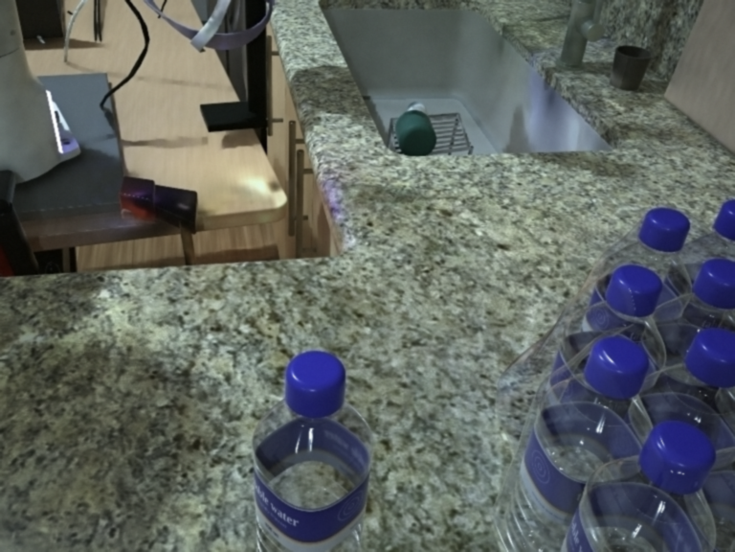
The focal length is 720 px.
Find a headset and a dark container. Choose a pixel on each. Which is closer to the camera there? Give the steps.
Headset: at (201, 37), depth: about 90.5 cm
Dark container: at (631, 67), depth: about 114.0 cm
Depths: 90.5 < 114.0
Closer: headset
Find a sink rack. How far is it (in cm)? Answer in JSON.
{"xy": [434, 117], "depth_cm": 111.2}
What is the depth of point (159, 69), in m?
1.178
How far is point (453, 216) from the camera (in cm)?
82.8
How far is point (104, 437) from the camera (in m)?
0.545
